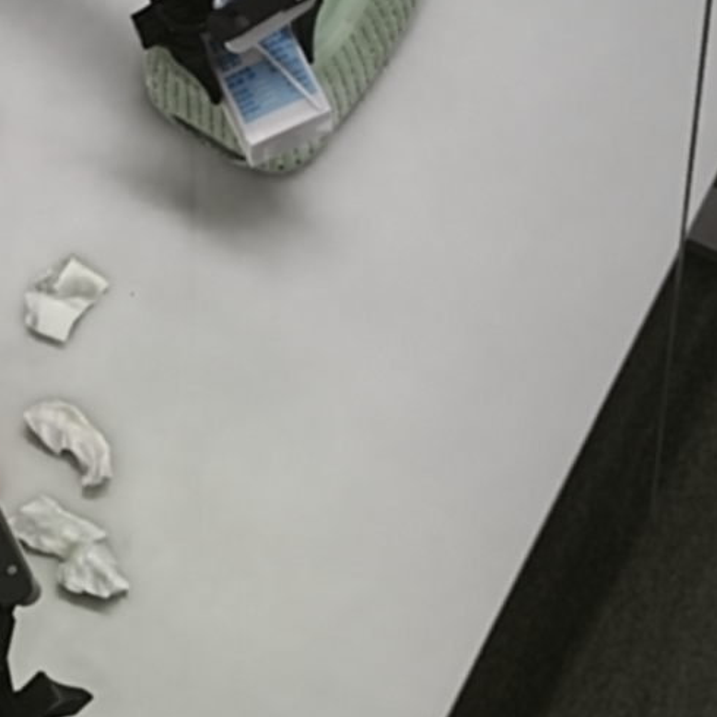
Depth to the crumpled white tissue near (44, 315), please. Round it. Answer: 2.9 m
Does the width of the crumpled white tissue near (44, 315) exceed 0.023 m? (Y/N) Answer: Y
